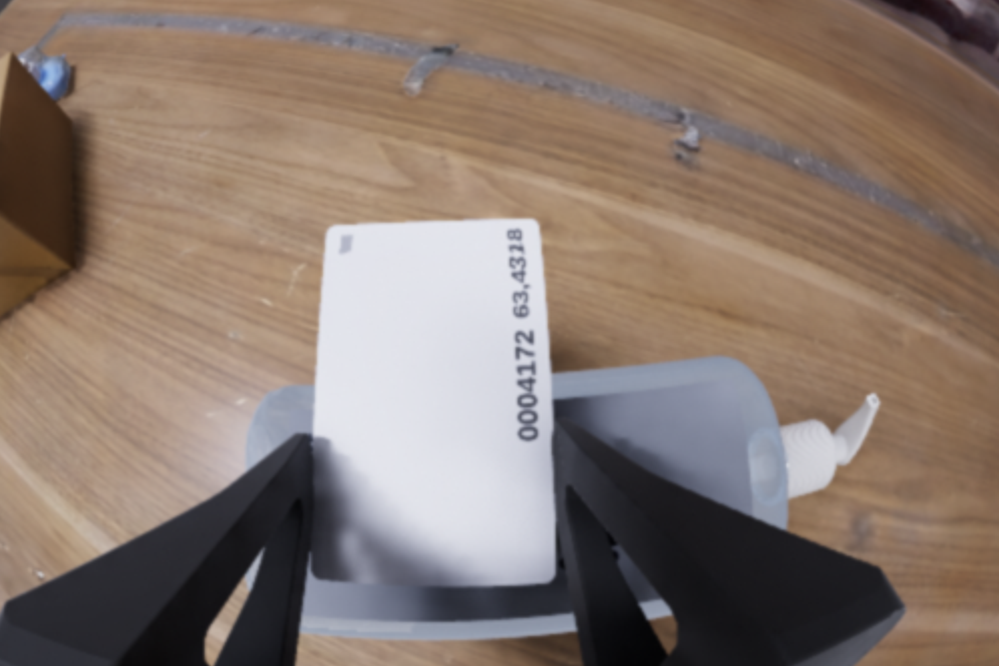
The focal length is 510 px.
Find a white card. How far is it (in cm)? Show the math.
Position in the image: (432, 470)
Endpoints: (315, 402), (551, 402)
Size in pixels = 551 - 315 = 236 px
Real size ≈ 5.4 cm
Distance from the camera = focal length · real size / size in pixels = 510 · 5.4 / 236 = 11.7 cm
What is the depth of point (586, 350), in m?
0.231
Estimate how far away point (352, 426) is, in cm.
11.1
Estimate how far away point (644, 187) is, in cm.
26.4
